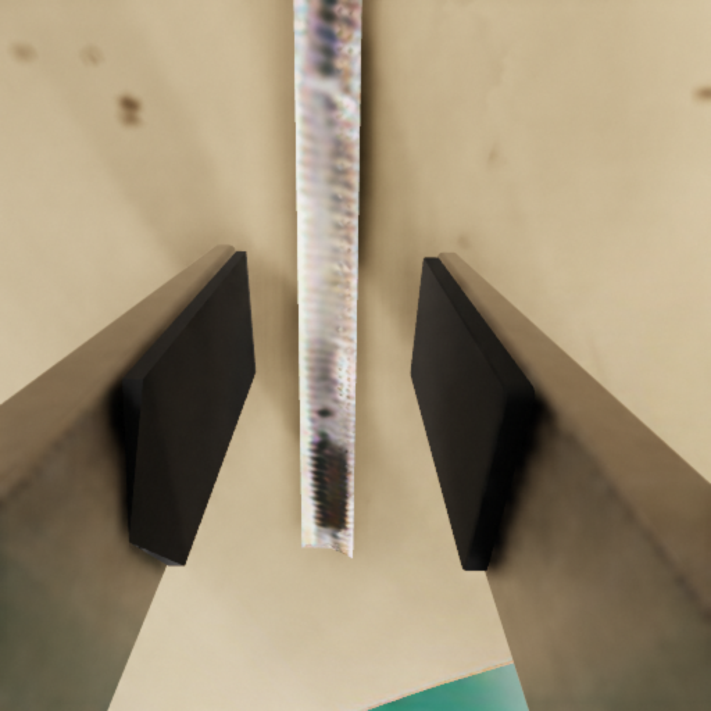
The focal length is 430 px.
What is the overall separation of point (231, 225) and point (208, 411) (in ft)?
0.172

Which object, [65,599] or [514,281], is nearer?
[65,599]

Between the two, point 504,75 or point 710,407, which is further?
point 710,407

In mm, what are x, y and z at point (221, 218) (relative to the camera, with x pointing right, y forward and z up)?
(-31, 98, 31)

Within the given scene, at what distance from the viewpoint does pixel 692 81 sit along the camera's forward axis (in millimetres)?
88

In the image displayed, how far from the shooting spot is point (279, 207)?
0.098 meters

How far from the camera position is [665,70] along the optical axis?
0.288ft

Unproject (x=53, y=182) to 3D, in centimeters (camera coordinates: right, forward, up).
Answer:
(-6.6, 9.4, 3.8)

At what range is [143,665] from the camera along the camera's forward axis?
145mm

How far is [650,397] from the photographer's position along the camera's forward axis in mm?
114

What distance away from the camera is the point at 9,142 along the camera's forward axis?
0.091 metres

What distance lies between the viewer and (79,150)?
92 mm

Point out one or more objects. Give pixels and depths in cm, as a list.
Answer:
- thin white strip [322,214]: 8.9 cm

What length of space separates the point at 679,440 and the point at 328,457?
0.097 metres

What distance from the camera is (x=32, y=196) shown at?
0.095 meters

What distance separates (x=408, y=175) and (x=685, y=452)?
0.353ft

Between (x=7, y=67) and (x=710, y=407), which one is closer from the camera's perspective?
(x=7, y=67)
